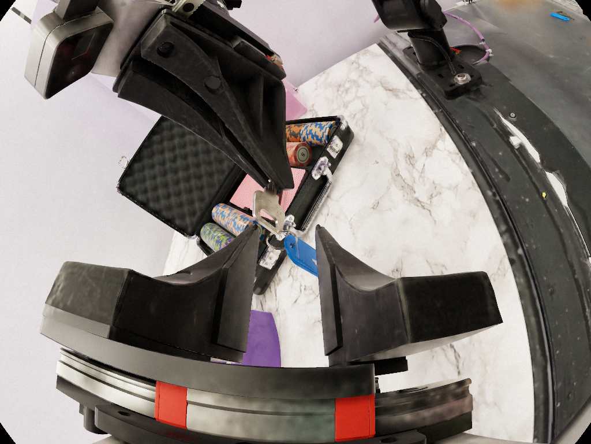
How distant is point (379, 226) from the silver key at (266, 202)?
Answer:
17.6 cm
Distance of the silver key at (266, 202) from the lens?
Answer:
13.8 cm
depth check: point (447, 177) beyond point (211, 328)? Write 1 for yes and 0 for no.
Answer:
1
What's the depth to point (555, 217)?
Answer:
13.8 cm
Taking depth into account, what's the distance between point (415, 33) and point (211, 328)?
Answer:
43.8 cm
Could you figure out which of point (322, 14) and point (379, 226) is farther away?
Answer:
point (322, 14)
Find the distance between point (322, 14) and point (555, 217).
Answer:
63.3 cm
